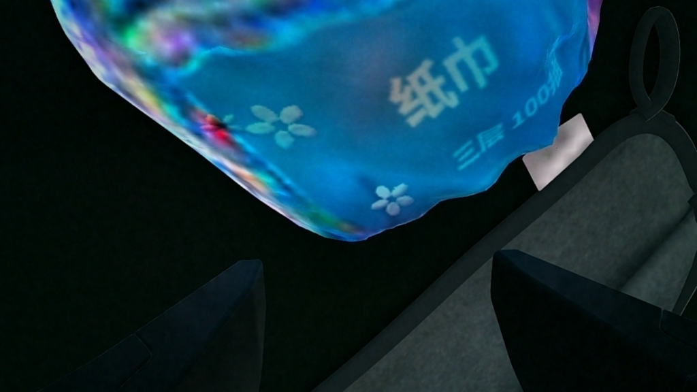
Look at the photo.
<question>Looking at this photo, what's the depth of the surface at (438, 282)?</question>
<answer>20.8 cm.</answer>
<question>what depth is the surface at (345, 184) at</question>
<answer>15.9 cm.</answer>
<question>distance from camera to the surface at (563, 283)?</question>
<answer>8.8 cm.</answer>
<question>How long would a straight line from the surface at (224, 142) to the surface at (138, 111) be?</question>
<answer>3.1 cm.</answer>
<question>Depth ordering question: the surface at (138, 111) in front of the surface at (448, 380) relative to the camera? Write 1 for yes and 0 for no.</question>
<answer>1</answer>
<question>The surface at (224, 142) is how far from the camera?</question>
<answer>16.1 cm.</answer>
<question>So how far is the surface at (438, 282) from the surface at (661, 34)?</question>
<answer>11.4 cm.</answer>
